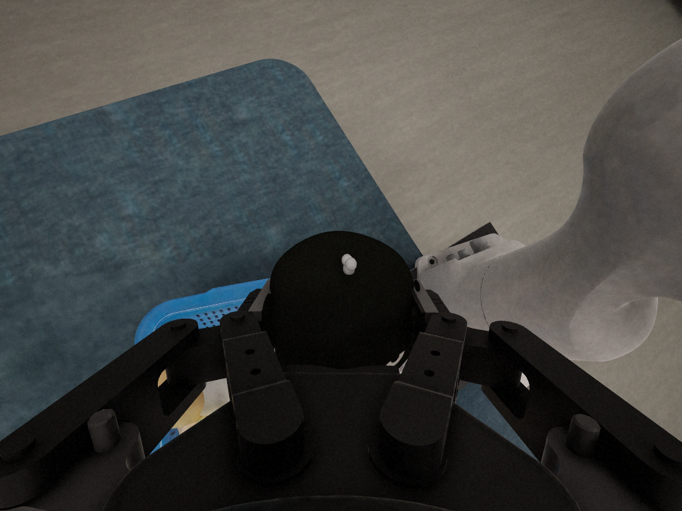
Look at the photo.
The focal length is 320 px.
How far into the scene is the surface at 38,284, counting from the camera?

0.380 m.

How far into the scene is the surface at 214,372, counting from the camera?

0.110 m.

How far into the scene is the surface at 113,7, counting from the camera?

1.310 m.

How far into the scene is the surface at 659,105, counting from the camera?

0.142 m.

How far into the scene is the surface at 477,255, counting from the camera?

0.404 m.

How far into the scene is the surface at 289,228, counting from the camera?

0.467 m.

